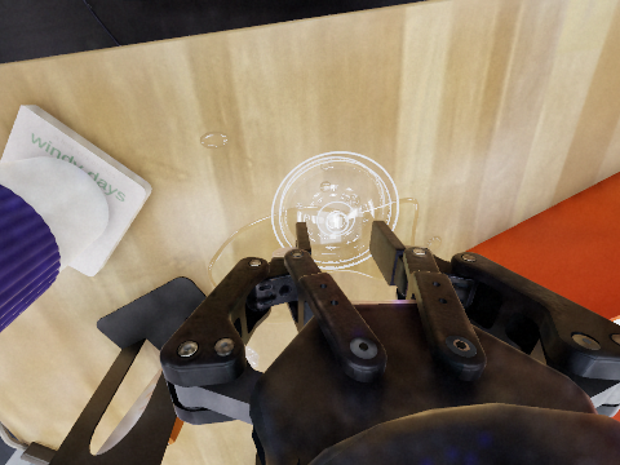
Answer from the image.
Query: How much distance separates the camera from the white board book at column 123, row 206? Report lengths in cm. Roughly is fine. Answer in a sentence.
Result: In camera coordinates, the white board book at column 123, row 206 has a depth of 19 cm.
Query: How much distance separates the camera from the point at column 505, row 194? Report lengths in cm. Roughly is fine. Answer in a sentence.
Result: In camera coordinates, the point at column 505, row 194 has a depth of 23 cm.
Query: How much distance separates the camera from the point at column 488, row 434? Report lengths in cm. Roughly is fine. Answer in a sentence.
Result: In camera coordinates, the point at column 488, row 434 has a depth of 4 cm.
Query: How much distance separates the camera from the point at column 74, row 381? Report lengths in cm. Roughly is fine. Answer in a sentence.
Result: In camera coordinates, the point at column 74, row 381 has a depth of 29 cm.
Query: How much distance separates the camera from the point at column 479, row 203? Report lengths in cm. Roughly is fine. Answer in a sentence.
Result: In camera coordinates, the point at column 479, row 203 has a depth of 23 cm.
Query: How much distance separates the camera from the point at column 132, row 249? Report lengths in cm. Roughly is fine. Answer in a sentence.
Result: In camera coordinates, the point at column 132, row 249 has a depth of 22 cm.
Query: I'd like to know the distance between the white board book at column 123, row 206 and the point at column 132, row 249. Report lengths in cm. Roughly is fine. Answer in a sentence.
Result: The distance of the white board book at column 123, row 206 from the point at column 132, row 249 is about 5 cm.
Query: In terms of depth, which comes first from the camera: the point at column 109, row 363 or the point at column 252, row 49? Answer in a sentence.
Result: Of the point at column 109, row 363 and the point at column 252, row 49, the one in front from the camera's view is the point at column 252, row 49.
